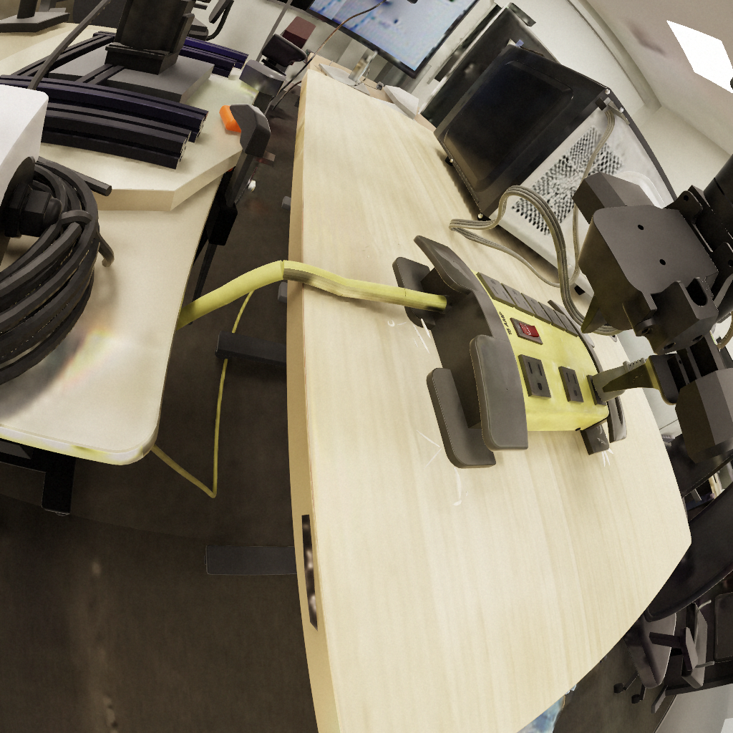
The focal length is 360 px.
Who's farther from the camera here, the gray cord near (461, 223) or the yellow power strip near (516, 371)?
gray cord
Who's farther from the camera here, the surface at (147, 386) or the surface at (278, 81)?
surface at (278, 81)
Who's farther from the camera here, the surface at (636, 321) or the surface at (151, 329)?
surface at (151, 329)
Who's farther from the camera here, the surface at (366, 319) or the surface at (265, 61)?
surface at (265, 61)
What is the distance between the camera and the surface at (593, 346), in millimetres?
324
